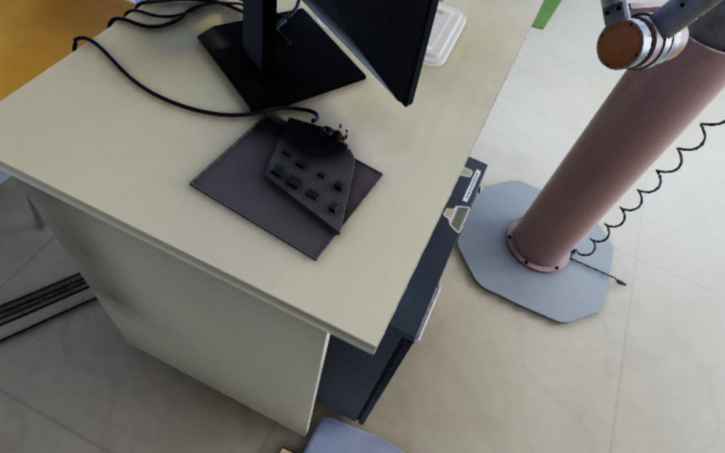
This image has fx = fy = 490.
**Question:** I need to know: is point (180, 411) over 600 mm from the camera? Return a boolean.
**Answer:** true

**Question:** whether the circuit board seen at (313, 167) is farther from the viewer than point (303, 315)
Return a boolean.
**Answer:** true

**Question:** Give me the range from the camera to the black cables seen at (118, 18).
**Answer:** 786 mm

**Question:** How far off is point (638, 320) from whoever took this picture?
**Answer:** 1502 mm

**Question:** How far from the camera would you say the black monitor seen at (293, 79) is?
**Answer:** 756 mm

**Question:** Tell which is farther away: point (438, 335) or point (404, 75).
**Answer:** point (438, 335)

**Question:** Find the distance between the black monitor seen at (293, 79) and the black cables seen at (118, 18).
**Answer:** 304 mm

